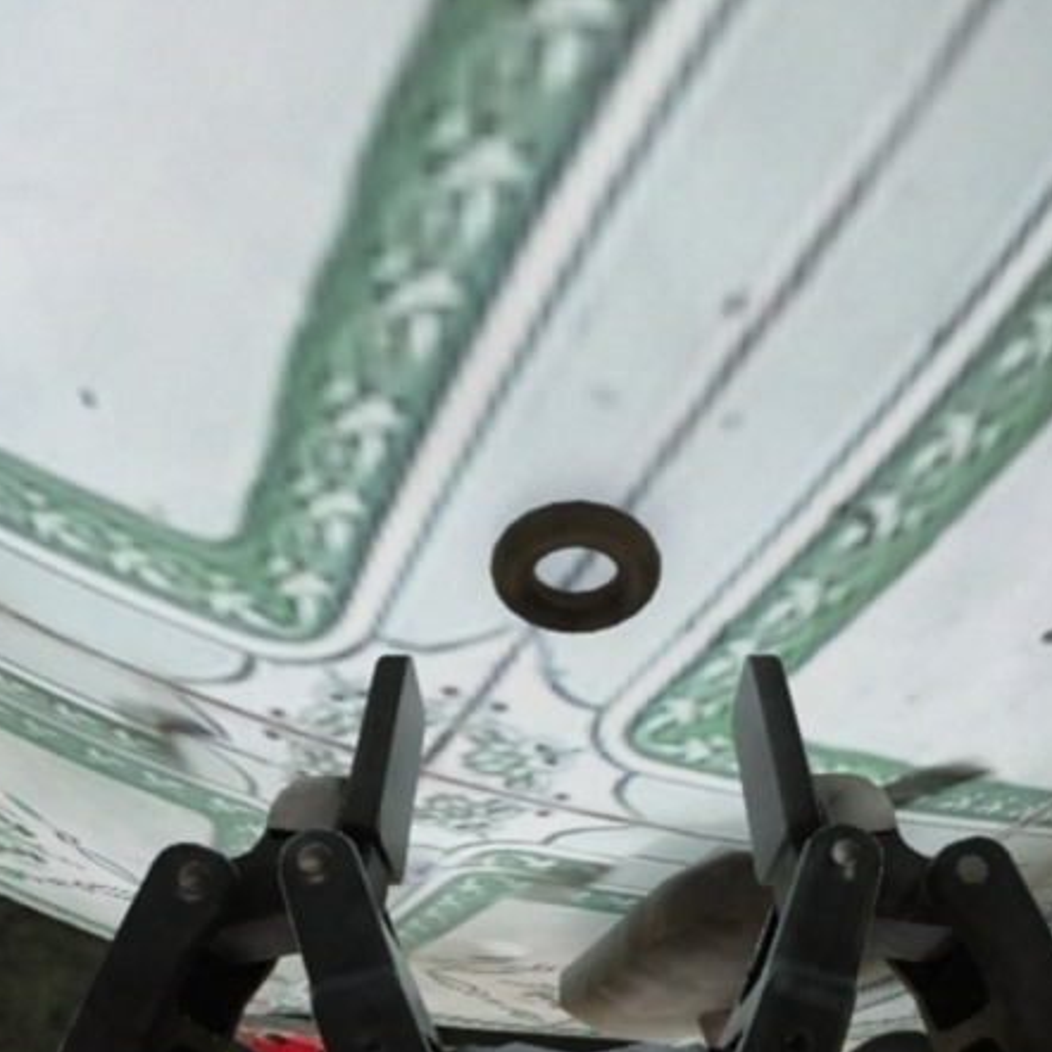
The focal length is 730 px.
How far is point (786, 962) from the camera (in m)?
0.07
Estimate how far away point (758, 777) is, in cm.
11.3
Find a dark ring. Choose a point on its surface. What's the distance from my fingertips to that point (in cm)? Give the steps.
Where the fingertips would meet: pixel (579, 668), depth ~ 13.6 cm
Dark ring: pixel (555, 610), depth ~ 17.4 cm
Forward = object depth - fingertip depth = 17.4 - 13.6 = 3.8 cm
Right of the fingertips ~ -0.5 cm
Down from the fingertips ~ -0.4 cm
Total distance = sqrt(forward**2 + right**2 + down**2) = sqrt(3.8**2 + (-0.5)**2 + (-0.4)**2) = 3.9 cm
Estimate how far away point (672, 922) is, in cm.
25.2
